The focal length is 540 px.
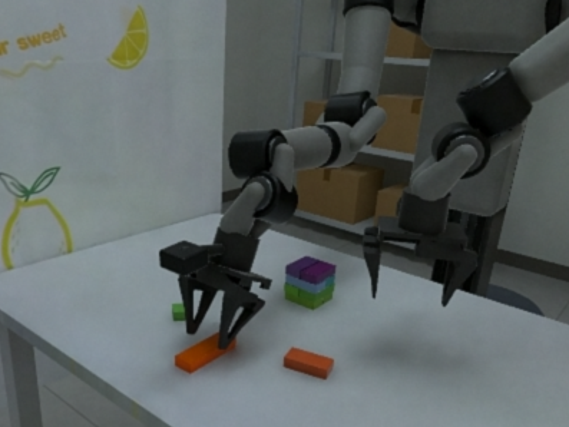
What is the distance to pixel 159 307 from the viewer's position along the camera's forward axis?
2.641 ft

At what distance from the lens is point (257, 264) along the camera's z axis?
0.994 meters

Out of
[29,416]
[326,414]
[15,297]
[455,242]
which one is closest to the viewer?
[326,414]

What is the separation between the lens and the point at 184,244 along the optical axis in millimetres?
619

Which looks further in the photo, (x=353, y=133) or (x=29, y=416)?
(x=29, y=416)

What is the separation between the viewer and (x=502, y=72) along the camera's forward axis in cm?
59.3

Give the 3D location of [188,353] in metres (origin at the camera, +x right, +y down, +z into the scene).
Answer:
(-0.122, 0.177, 0.663)

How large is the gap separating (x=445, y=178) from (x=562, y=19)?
1.442 feet

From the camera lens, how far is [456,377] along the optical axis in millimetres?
686

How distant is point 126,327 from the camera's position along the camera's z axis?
2.430 ft

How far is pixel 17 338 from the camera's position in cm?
85.3

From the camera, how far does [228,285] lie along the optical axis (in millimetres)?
640

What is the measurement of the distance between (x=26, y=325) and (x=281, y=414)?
0.387 metres

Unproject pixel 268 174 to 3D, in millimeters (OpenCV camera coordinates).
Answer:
(-20, -46, 651)

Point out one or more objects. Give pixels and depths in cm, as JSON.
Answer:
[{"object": "orange block", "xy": [187, 361], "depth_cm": 64.5}]

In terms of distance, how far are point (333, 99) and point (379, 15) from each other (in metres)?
0.162

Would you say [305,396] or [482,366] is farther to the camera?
[482,366]

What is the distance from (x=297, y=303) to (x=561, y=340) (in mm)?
391
